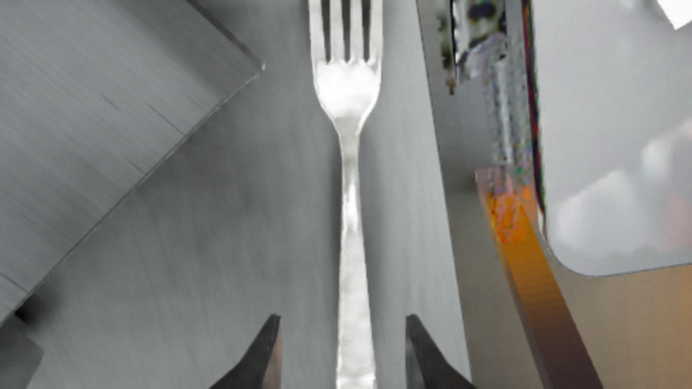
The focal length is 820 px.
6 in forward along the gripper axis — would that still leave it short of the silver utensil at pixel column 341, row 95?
No

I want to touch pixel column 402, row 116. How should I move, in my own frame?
Right by 0.8 in, up by 1.6 in, forward by 3.7 in

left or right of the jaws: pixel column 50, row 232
Left

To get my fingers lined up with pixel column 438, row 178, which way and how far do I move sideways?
Right by 1.4 in

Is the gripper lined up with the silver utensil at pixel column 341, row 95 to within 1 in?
No

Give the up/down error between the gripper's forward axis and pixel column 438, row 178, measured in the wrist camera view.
Up by 0.7 in

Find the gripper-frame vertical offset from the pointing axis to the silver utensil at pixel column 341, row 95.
Up by 1.9 in

